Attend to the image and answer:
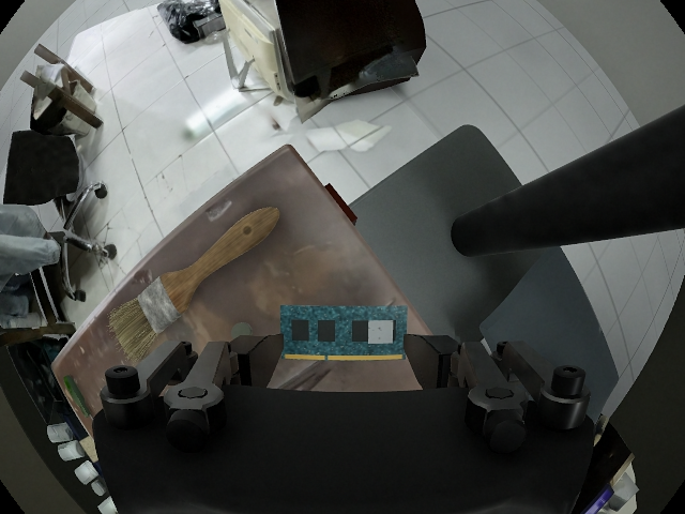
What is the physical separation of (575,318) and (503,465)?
692 mm

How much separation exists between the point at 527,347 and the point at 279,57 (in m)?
0.967

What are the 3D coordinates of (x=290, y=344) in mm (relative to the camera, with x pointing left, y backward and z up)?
(28, -145, -47)

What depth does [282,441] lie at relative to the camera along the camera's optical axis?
0.037 metres

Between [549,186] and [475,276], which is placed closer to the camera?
[549,186]

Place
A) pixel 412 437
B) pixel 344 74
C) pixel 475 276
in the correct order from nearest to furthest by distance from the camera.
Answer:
pixel 412 437 → pixel 475 276 → pixel 344 74

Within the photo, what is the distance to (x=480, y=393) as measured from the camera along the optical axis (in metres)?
0.040

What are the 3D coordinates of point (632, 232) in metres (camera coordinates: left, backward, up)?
(-0.365, -0.219, 0.030)

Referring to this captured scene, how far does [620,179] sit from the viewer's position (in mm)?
200

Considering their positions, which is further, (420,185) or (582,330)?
(420,185)

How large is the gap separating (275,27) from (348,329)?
0.862 meters

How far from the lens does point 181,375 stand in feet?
0.208

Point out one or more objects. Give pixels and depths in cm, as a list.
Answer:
- cloth-draped chair (27, 232): 49.3 cm
- teal memory board (330, 338): 14.4 cm
- wooden handled brush (147, 321): 19.9 cm

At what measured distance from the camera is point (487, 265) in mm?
763

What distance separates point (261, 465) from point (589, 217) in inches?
16.68

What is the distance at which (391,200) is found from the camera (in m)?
0.769

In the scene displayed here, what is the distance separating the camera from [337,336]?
145 millimetres

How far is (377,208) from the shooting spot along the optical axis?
768 millimetres
